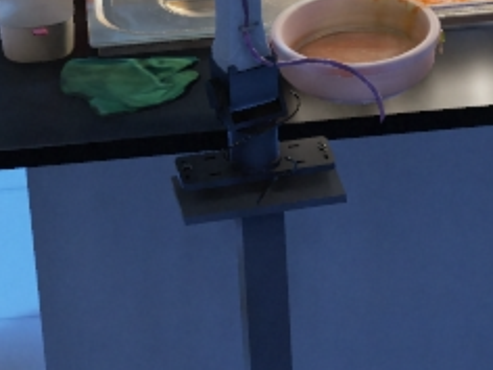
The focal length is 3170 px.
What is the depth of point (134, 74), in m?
4.320
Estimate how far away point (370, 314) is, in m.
4.532
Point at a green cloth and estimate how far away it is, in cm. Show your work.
Position in the image: (132, 80)
Opposite edges: (60, 87), (192, 87)
Size in pixels = 192 - 60 = 132 px
True size ≈ 18.0 cm
Distance = focal length · true size / size in pixels = 3170 · 18.0 / 132 = 432.3 cm
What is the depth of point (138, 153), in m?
4.202
